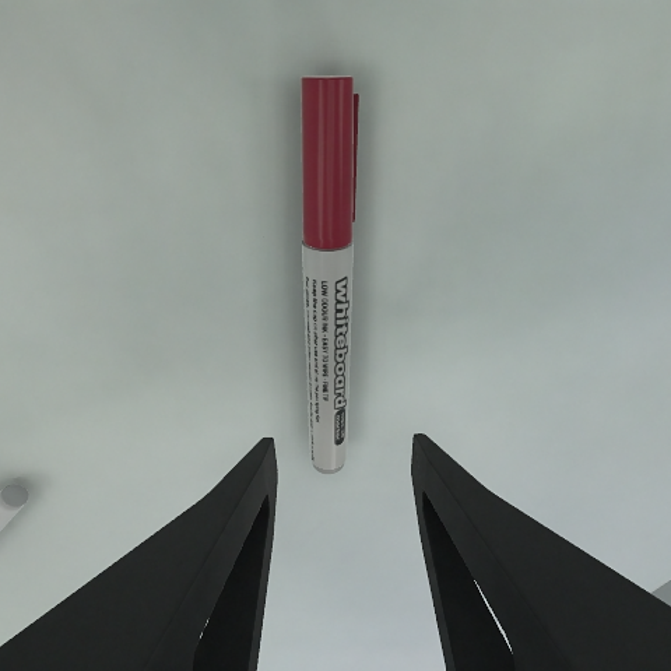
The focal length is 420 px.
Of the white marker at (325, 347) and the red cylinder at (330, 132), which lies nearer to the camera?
That would be the red cylinder.
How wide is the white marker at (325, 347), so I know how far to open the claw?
Looks like 1.6 cm.
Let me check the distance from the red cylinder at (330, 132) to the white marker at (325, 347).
Just about 6.7 cm.
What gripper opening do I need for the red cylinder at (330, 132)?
Looks like 1.5 cm.
